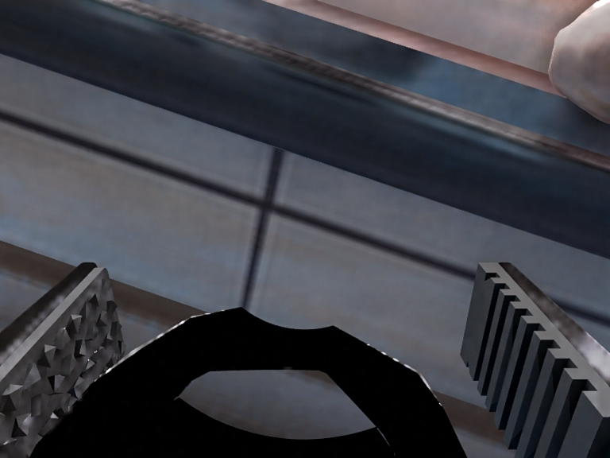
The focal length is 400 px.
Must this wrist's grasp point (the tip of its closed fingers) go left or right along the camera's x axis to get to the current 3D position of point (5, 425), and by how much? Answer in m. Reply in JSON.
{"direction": "left", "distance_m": 0.039}

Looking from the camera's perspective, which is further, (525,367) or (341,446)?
(525,367)

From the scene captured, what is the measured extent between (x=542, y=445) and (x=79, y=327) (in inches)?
3.06

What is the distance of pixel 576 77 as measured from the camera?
0.092 m

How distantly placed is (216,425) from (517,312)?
0.217 feet

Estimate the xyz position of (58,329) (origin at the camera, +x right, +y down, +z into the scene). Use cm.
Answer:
(-4.1, 1.7, 6.7)

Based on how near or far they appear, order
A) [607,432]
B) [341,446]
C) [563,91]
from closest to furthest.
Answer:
1. [341,446]
2. [607,432]
3. [563,91]

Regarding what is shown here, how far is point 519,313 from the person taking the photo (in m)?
0.069

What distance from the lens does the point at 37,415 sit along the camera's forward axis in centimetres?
6.1

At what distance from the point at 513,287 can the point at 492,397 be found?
0.071 feet

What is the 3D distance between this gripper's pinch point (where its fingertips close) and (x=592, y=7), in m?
0.098

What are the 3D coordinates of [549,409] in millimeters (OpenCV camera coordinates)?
(36, 27, 60)

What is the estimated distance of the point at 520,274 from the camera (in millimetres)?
79

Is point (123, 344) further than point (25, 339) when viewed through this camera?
Yes

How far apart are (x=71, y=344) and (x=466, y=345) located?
3.10 inches

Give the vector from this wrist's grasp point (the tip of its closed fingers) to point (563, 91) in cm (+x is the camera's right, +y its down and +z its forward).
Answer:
(6.5, -5.1, 1.1)

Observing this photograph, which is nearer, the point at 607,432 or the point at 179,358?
the point at 179,358

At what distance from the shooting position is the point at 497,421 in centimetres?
7.4

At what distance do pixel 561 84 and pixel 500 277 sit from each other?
54mm

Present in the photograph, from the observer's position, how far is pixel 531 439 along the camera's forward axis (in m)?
0.064

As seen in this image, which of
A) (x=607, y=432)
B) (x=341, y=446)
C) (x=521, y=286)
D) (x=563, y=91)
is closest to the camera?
(x=341, y=446)

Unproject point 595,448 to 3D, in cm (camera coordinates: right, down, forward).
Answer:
(3.6, 2.7, 5.0)

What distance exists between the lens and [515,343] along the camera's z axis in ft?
0.223

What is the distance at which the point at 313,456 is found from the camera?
1.6 centimetres

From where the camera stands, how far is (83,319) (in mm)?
75

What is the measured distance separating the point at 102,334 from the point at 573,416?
81mm
